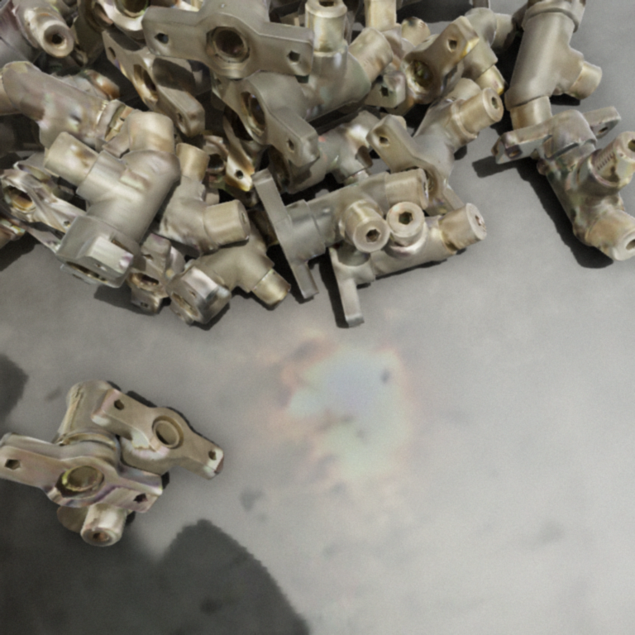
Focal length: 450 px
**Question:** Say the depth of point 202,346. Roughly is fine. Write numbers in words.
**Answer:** five inches

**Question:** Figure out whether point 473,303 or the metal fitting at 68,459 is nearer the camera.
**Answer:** the metal fitting at 68,459

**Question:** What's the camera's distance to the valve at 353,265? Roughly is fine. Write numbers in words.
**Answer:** five inches

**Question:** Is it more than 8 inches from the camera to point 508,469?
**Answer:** no

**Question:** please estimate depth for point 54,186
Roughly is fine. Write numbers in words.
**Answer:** five inches

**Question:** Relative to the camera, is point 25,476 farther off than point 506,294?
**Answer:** no

